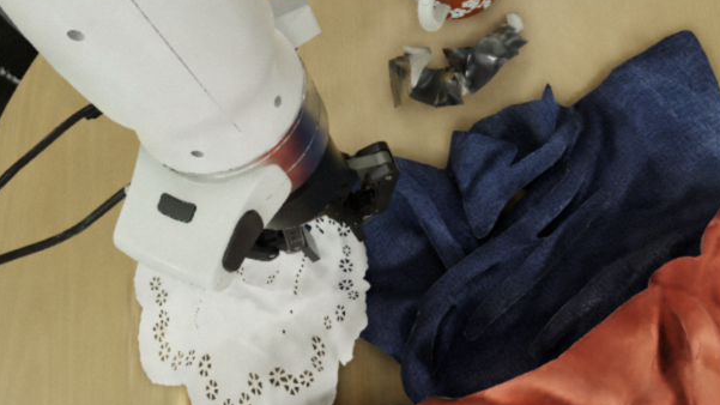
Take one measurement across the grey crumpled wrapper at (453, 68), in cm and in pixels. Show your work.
True size ≈ 12.0 cm
Opposite edges: (390, 88), (521, 47)
Apparent size = √((521 - 390)² + (88 - 47)²) = 137 px
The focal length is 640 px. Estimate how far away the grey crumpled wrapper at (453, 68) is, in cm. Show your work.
Depth = focal length · true size / apparent size = 640 · 12.0 / 137 = 56.1 cm
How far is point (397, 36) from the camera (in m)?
0.617
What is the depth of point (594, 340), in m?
0.429
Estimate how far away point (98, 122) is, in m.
0.658
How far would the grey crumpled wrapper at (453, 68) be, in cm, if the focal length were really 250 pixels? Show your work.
Depth = focal length · true size / apparent size = 250 · 12.0 / 137 = 21.9 cm
